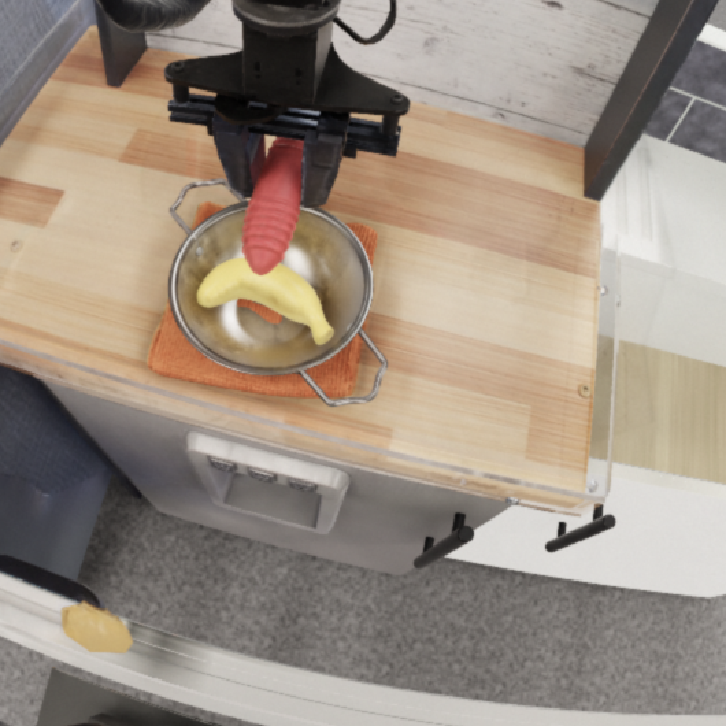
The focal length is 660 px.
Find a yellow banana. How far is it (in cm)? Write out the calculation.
Location: (232, 284)
Opposite edges: (209, 274), (323, 312)
Apparent size = √((323 − 209)² + (312 − 274)²) = 120 px
True size ≈ 5.9 cm
Distance from the camera = focal length × true size ÷ apparent size = 660 × 5.9 ÷ 120 = 32.5 cm
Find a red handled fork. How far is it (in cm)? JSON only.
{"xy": [273, 229], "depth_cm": 28.0}
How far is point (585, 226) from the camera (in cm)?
39.9
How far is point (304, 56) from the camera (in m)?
0.225
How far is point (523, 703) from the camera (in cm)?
76.9
